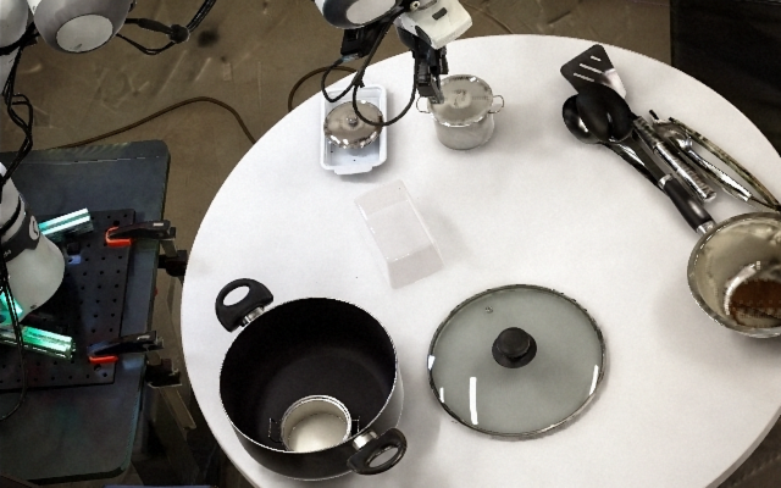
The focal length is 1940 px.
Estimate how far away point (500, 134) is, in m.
2.925
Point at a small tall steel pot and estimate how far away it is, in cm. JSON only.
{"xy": [463, 138], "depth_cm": 289.0}
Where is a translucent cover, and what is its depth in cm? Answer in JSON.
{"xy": [405, 239], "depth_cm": 275.8}
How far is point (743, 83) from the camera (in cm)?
327.3
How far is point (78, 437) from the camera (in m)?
2.690
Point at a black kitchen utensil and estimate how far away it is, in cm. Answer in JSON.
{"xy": [597, 98], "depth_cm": 289.9}
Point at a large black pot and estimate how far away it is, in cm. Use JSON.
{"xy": [359, 362], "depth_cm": 272.1}
